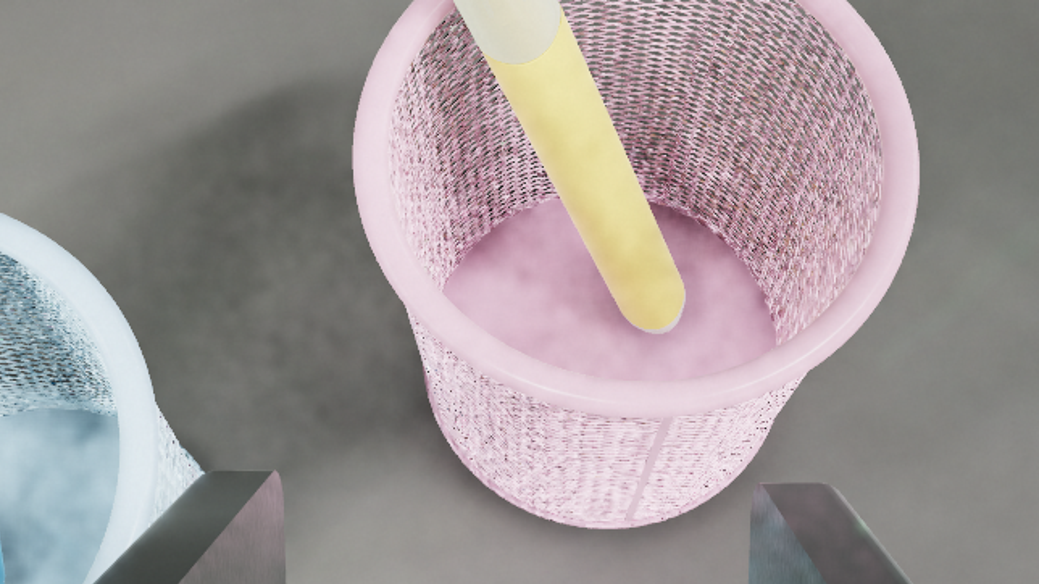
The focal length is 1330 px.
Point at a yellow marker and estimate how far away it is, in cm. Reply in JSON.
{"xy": [570, 125], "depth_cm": 23.3}
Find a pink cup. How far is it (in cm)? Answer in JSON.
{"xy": [534, 325], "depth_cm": 30.3}
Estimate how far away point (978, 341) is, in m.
0.306
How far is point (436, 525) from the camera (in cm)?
29.1
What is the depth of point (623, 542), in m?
0.290
